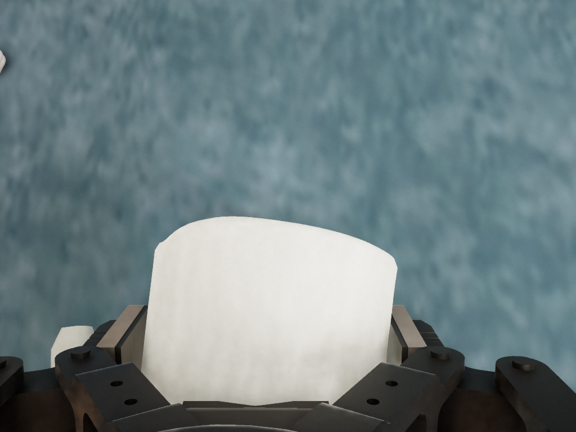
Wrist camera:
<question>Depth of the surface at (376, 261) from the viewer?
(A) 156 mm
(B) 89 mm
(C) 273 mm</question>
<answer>A</answer>
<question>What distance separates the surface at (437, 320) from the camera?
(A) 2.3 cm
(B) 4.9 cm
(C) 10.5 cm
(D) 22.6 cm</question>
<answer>D</answer>
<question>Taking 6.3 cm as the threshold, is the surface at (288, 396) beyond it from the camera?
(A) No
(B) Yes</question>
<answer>B</answer>
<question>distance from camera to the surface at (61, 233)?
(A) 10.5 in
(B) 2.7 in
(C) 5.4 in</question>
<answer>A</answer>
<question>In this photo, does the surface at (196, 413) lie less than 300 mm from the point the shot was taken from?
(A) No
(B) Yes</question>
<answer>B</answer>
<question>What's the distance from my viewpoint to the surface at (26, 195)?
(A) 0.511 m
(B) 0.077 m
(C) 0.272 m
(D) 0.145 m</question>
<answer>C</answer>
